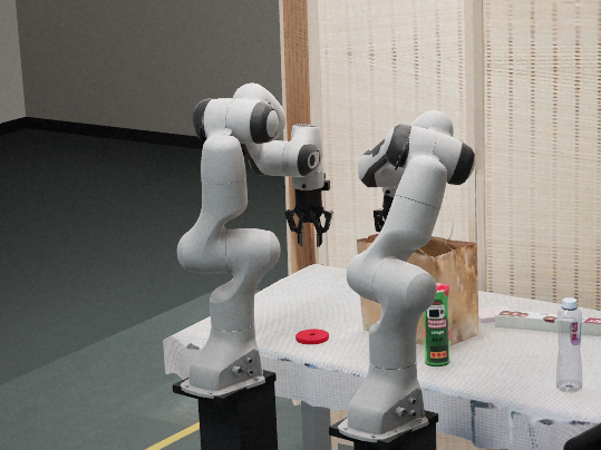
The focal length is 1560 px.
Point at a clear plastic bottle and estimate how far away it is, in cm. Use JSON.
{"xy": [571, 319], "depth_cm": 376.7}
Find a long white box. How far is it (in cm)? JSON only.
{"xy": [539, 321], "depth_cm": 424.7}
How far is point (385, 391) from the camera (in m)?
3.578
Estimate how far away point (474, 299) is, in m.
4.209
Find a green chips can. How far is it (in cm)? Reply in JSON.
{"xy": [433, 324], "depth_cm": 398.5}
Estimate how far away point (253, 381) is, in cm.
390.4
